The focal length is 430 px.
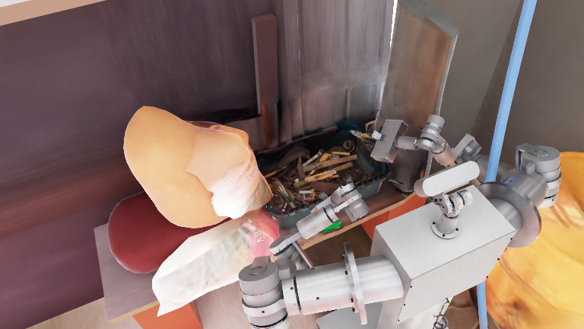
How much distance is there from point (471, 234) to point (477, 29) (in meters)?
1.44

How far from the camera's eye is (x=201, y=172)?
1.47 m

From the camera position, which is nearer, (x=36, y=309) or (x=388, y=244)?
(x=388, y=244)

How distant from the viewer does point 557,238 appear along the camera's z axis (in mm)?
1633

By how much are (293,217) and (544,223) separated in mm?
1005

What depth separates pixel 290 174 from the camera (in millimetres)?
2123

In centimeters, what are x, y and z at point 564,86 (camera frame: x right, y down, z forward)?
(132.6, -37.9, 207.7)

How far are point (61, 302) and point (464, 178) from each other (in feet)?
7.54

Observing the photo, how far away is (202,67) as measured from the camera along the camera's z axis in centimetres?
172.5

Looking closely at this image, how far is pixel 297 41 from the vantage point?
68.55 inches

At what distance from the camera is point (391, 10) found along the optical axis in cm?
183.3

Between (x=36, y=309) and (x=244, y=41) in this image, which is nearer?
(x=244, y=41)

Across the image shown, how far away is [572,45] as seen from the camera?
196.5 centimetres

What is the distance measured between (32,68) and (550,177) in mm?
1741

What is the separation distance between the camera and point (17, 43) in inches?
54.32

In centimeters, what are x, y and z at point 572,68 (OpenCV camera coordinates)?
(131.8, -45.1, 200.4)

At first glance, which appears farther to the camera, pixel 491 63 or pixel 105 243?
pixel 491 63
